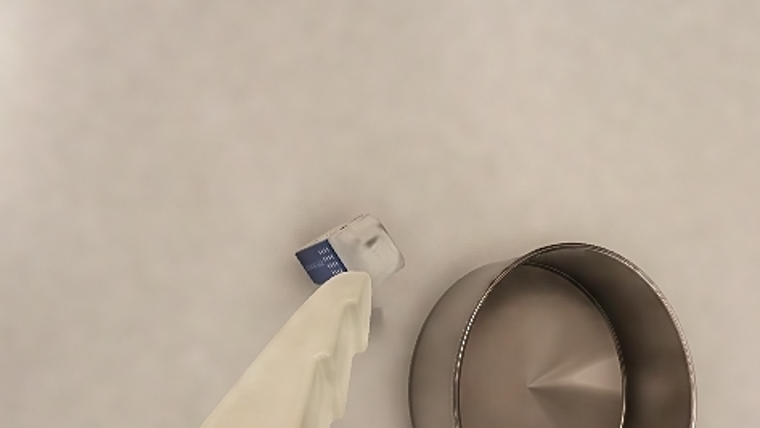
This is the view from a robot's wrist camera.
from the fingertips, is point x=85, y=314 under 20 centimetres away
(yes/no)
Answer: yes
Tool tip moves 6 centimetres along its heading. Still short of the metal bowl at x=558, y=420 afterwards? (yes/no)
Answer: no
Determine whether the gripper is lined up with point x=595, y=216 to a tolerance of 3.8 centimetres. (yes/no)
Answer: no
Is the gap between the fingertips and point x=262, y=219 smaller than 20 centimetres? (yes/no)
Answer: yes
State the lateral offset of the metal bowl at x=558, y=420 with respect to the gripper tips.
Answer: 2.4 centimetres right
